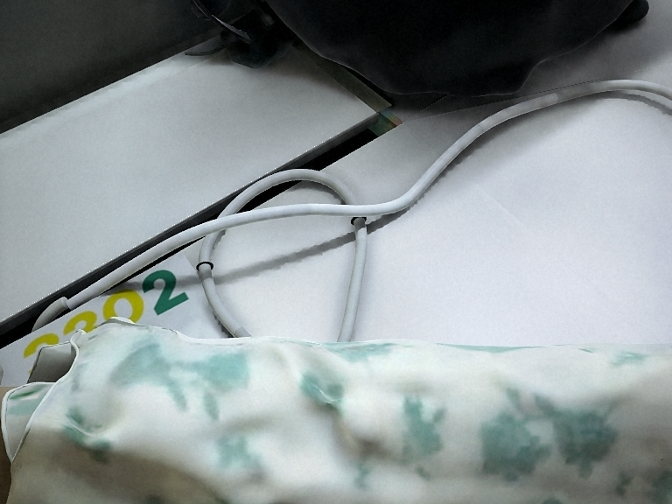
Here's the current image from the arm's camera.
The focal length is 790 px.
The distance between the lens and the white cable near x=235, y=205 is 20 inches.
Of the spot at pixel x=221, y=458 and the spot at pixel x=467, y=34, nearest the camera position is the spot at pixel x=221, y=458.
As for the spot at pixel x=518, y=326 and the spot at pixel x=325, y=411, the farther away is the spot at pixel x=518, y=326.
Measured from the camera, the spot at pixel x=503, y=199 is 21 inches away.
The camera sees the spot at pixel x=1, y=82 at a depth of 22 inches.
distance from the spot at pixel x=221, y=458 to the spot at pixel x=408, y=220 is roughly 15 inches
